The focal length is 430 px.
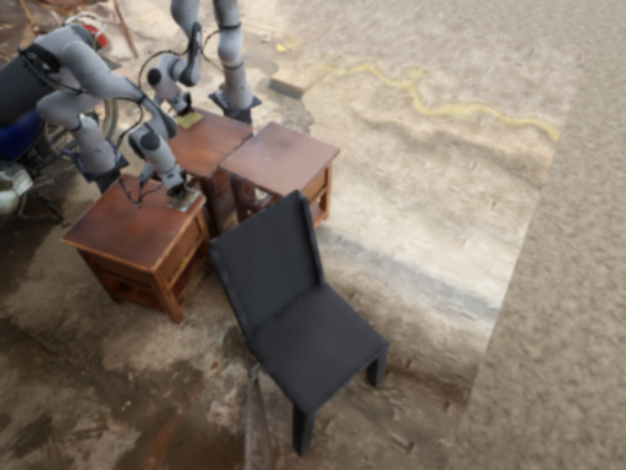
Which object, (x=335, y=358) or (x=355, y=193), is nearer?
(x=335, y=358)

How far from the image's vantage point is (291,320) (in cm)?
150.5

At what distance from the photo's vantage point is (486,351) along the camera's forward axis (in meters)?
1.878

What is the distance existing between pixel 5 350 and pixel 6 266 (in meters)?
0.478

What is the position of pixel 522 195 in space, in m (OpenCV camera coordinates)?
(1.208, -0.229, 2.465)

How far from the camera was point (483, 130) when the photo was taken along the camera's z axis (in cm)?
282.6

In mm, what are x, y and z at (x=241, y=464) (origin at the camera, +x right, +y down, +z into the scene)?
(-267, 856, 1597)

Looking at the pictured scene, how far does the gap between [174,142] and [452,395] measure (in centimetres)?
165.2

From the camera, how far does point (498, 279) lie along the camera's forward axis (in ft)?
6.920

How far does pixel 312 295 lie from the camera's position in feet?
5.140

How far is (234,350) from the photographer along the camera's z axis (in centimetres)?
187.0

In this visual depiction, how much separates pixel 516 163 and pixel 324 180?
4.325 ft

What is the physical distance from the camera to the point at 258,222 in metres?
1.289

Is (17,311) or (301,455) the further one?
(17,311)

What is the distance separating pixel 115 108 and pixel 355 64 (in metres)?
1.774

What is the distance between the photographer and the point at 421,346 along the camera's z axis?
1.889 m
